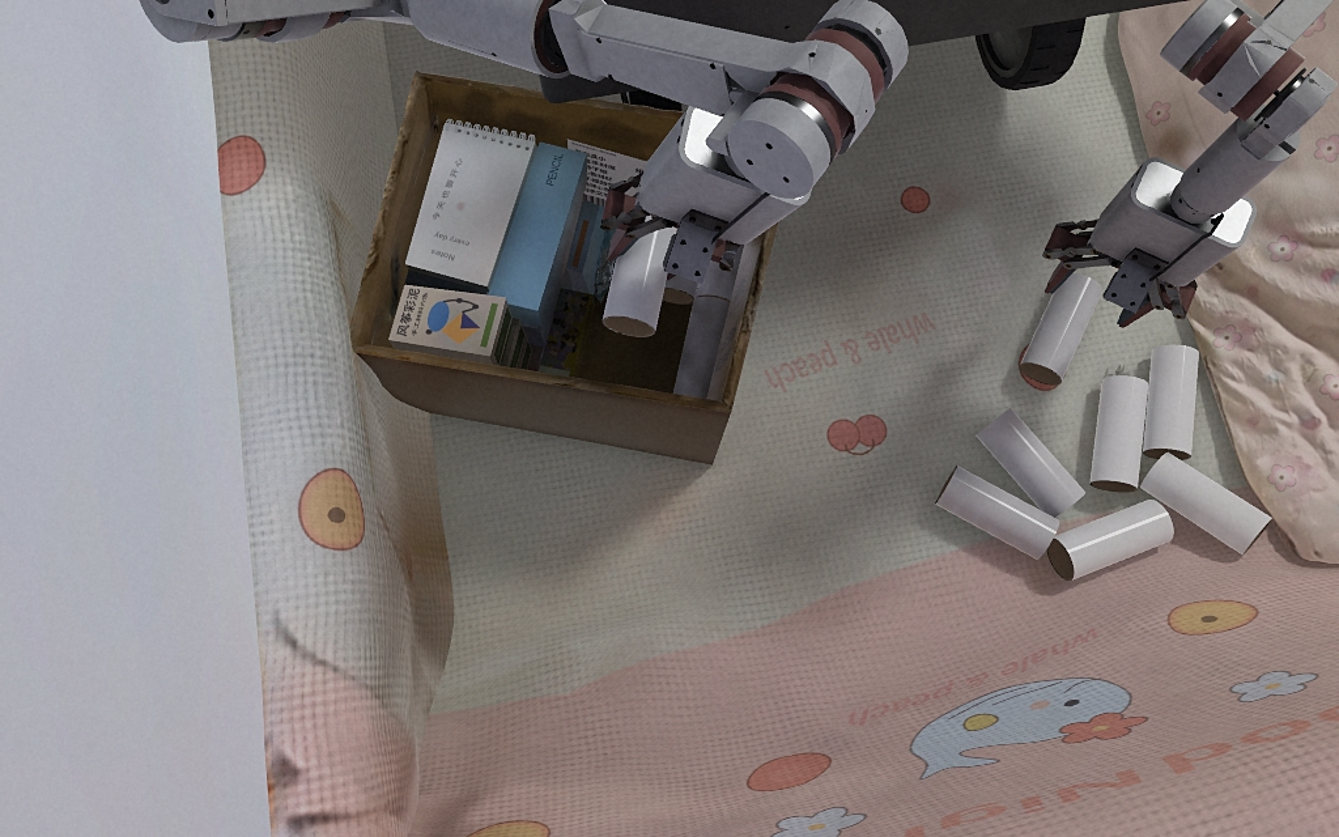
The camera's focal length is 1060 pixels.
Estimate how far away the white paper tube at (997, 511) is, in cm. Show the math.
True size ~ 10.3 cm
Edge pixels: (945, 483), (1051, 541)
Size in the image = sqrt((1051 - 945)**2 + (541 - 483)**2) = 121 px
Depth = focal length * true size / size in the image = 1060 * 10.3 / 121 = 90.2 cm
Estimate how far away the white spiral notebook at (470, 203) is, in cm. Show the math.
True size ~ 14.1 cm
Edge pixels: (449, 281), (493, 126)
Size in the image = sqrt((493 - 449)**2 + (281 - 126)**2) = 161 px
Depth = focal length * true size / size in the image = 1060 * 14.1 / 161 = 92.8 cm
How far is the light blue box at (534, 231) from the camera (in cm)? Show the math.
True size ~ 5.4 cm
Edge pixels: (511, 224), (568, 242)
Size in the image = sqrt((568 - 511)**2 + (242 - 224)**2) = 60 px
Depth = focal length * true size / size in the image = 1060 * 5.4 / 60 = 95.4 cm
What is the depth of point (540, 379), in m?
0.817
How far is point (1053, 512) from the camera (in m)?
0.959
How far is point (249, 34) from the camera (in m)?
0.610
